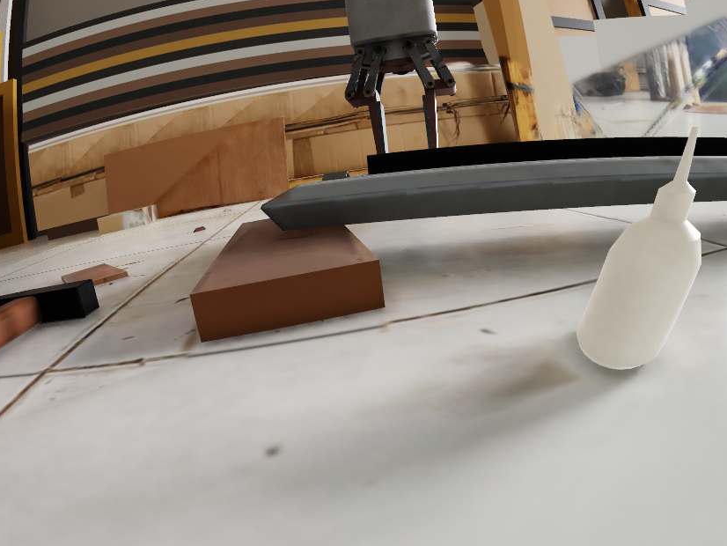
Input: Can you tell how much farther the camera is from the spot at (x=344, y=281) than from the white glue bottle at (x=627, y=298)? Answer in millimeters.
Output: It's 69 millimetres farther away.
Input: The white glue bottle at (x=627, y=298) is how far from the small brown wood scrap at (x=100, y=275)? Answer in millimeters.
Output: Just about 331 millimetres.
Input: how far behind the spot at (x=660, y=244), depth-wise, is the small brown wood scrap at (x=100, y=275)? Answer in millimeters.
Output: The small brown wood scrap at (x=100, y=275) is 214 millimetres farther back.
Input: Between the spot at (x=344, y=281) and the large brown wooden board at (x=159, y=167), what's the distance? Answer in millimeters.
Output: Around 940 millimetres, point to point.
